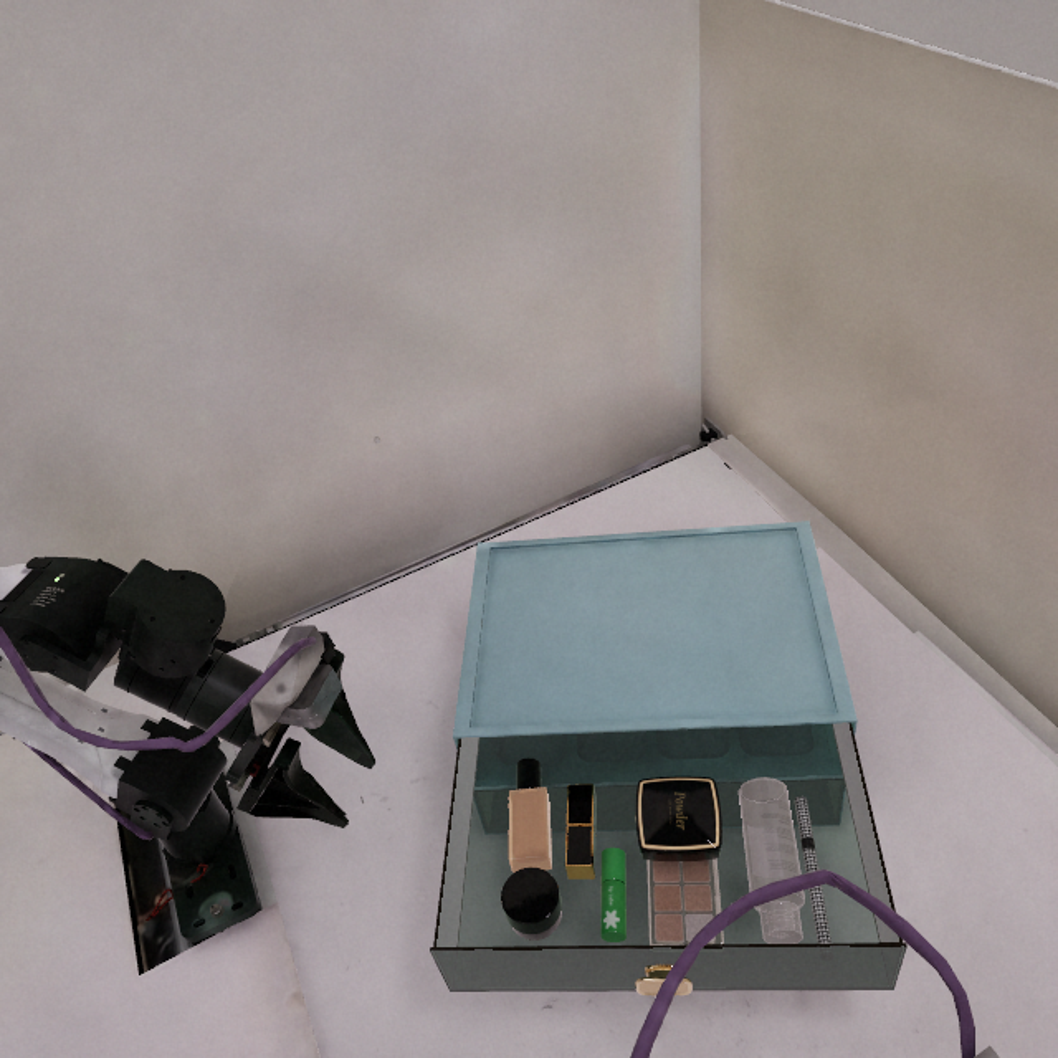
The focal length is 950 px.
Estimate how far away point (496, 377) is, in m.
1.140
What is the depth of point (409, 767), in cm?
97.3
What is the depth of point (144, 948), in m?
0.877
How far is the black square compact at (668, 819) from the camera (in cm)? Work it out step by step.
True size ≈ 6.7 cm
Edges: (636, 819), (722, 819)
Size in pixels = 722 - 636 = 86 px
Distance = focal length · true size / size in pixels = 950 · 6.7 / 86 = 74.0 cm
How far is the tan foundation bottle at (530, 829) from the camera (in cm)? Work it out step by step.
True size ≈ 3.4 cm
Edges: (509, 829), (550, 829)
Size in pixels = 550 - 509 = 41 px
Distance = focal length · true size / size in pixels = 950 · 3.4 / 41 = 78.8 cm
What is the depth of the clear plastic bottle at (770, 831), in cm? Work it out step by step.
True size ≈ 3.8 cm
Edges: (744, 835), (793, 828)
Size in pixels = √((793 - 744)² + (835 - 828)²) = 49 px
Distance = focal length · true size / size in pixels = 950 · 3.8 / 49 = 73.7 cm
